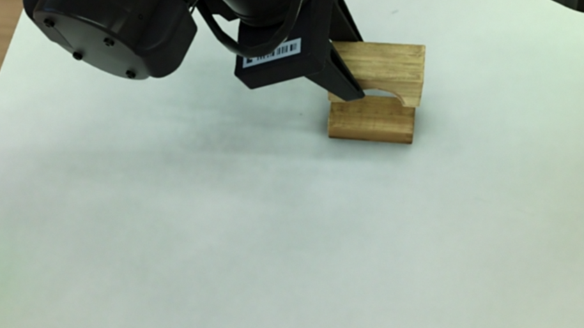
Input: What's the depth to the wooden building block located at (402, 73) (cm)?
Output: 49.1 centimetres
Input: how far is point (51, 122) from the wooden building block located at (402, 73) in real life
In cm, please.
Output: 26.6 centimetres
Input: In this picture, how far from the camera is point (51, 122) (cm)?
Output: 58.5 centimetres
Input: Distance from camera to point (89, 114): does it exceed 100 centimetres?
Output: No
Input: What's the 3D distance point (292, 194) to point (89, 114) (cm)?
Output: 16.7 centimetres
